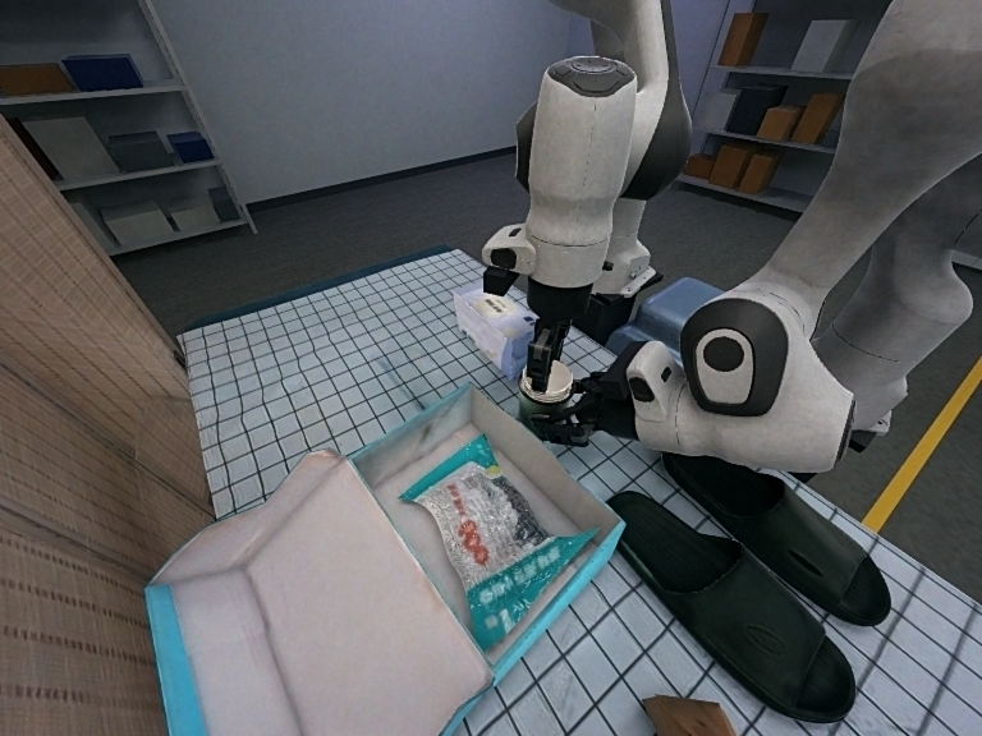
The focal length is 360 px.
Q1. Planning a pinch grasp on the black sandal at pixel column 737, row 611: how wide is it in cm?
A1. 11 cm.

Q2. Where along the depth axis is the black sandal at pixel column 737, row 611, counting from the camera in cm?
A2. 37 cm.

